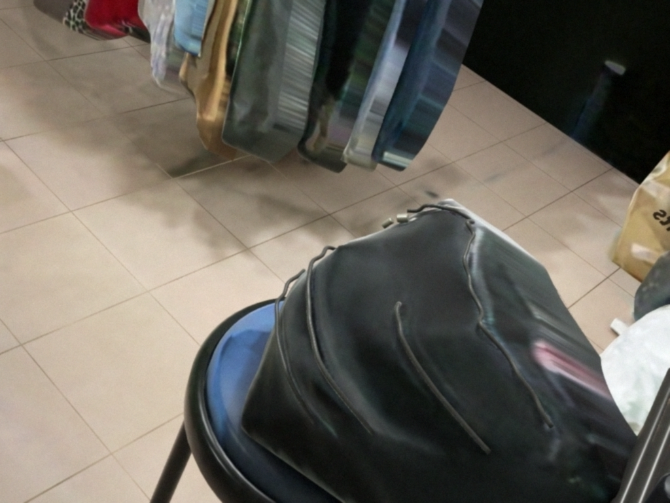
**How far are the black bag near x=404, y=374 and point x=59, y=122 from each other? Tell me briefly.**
Around 1.85 metres.

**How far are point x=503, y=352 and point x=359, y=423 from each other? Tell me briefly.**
Around 0.13 metres.

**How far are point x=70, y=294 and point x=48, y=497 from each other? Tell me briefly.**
Around 0.50 metres.

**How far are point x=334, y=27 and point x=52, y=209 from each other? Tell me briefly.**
Around 0.82 metres.

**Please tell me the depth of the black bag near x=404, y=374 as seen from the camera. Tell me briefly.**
0.62 metres.

